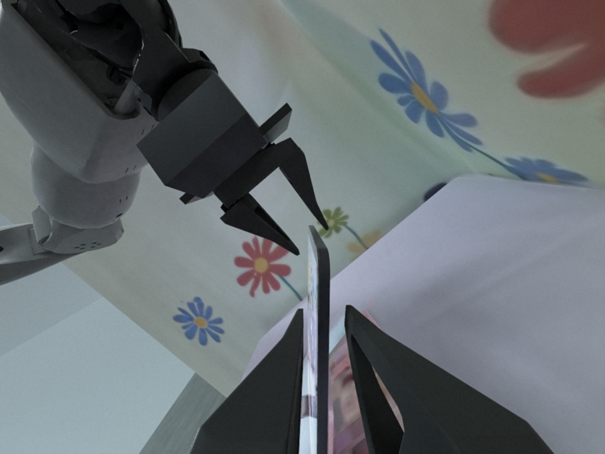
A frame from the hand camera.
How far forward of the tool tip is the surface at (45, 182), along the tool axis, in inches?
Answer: ~5.7 inches
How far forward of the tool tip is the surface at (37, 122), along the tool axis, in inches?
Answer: ~4.0 inches
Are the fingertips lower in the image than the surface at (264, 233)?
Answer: yep
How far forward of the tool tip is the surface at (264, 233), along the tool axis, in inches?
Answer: ~2.6 inches
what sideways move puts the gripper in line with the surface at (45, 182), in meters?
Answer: left: 0.305 meters
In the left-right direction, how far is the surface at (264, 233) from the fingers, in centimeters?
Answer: left: 4.4 centimeters
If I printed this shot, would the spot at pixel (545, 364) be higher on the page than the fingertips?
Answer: nope
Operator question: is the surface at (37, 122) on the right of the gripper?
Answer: nope
